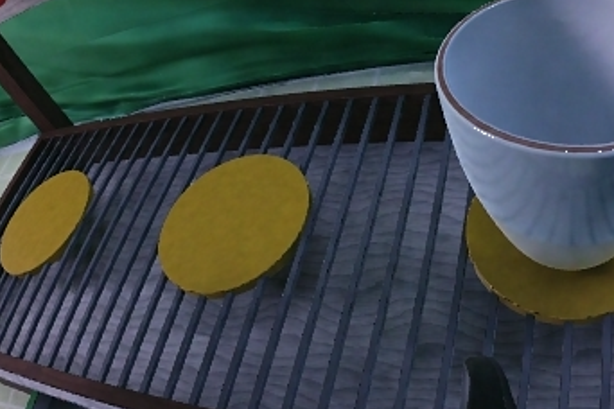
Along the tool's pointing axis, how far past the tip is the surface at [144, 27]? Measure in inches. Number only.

12.6

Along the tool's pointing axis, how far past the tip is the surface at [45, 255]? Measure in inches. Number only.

5.7

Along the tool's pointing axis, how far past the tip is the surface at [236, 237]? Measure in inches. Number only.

4.4

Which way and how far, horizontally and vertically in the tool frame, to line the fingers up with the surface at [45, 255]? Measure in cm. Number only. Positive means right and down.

[-22.3, 2.2]

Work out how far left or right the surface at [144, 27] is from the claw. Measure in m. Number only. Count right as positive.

-0.224

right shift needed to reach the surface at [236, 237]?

nope

